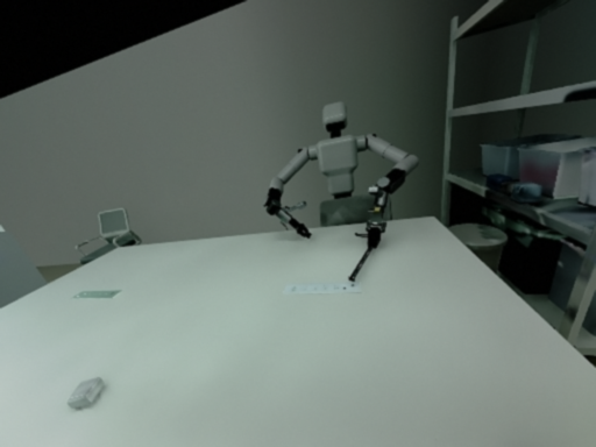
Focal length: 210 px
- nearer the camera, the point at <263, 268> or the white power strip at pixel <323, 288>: white power strip at pixel <323, 288>
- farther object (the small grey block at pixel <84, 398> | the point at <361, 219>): point at <361, 219>
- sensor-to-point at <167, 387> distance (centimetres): 58.3
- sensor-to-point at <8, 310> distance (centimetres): 115.9
